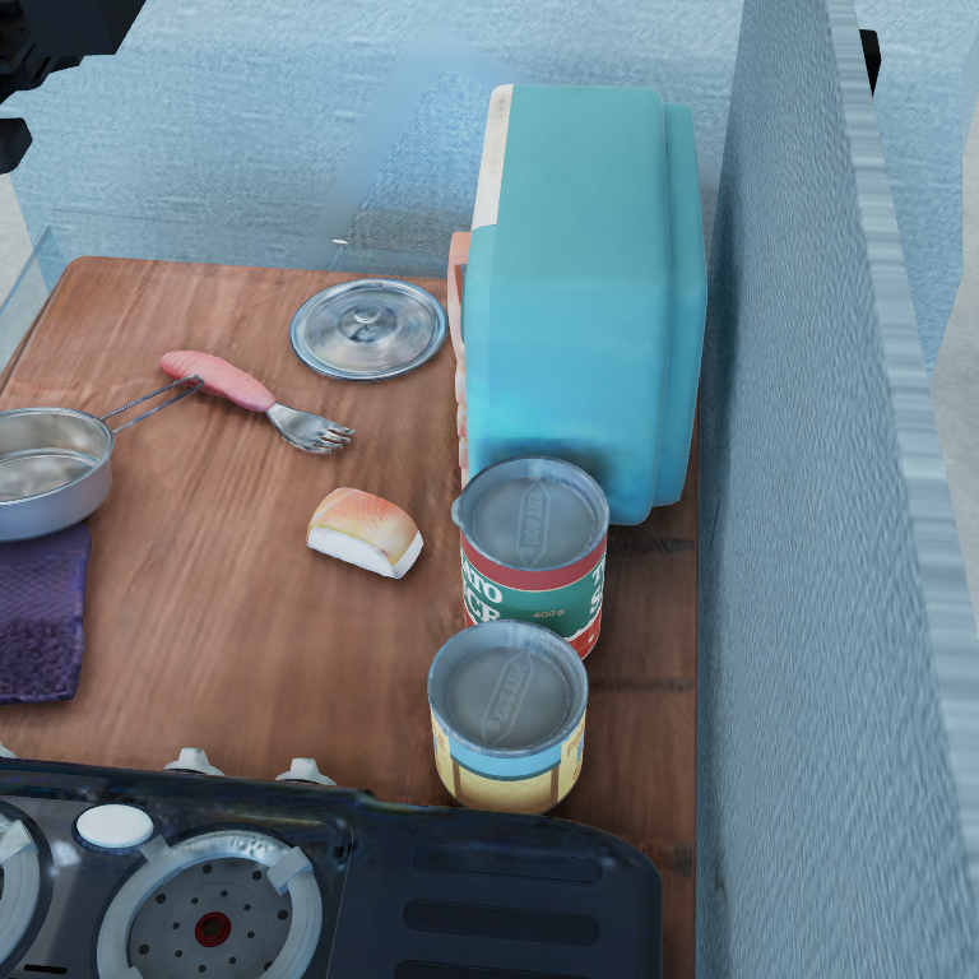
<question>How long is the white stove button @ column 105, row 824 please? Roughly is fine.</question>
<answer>0.03 metres</answer>
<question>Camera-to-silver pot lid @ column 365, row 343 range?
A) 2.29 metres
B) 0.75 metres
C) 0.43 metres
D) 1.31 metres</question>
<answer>B</answer>
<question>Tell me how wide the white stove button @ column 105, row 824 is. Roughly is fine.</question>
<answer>0.02 metres</answer>
